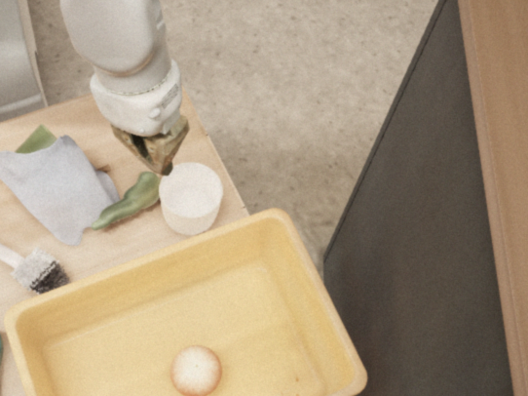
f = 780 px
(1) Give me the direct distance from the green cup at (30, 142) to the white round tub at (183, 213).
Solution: Approx. 25.6 cm
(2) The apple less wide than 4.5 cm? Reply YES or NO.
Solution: NO
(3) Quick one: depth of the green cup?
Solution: Approx. 118.1 cm
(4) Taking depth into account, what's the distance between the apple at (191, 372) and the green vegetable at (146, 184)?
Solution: Approx. 30.6 cm
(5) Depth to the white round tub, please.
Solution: Approx. 122.8 cm
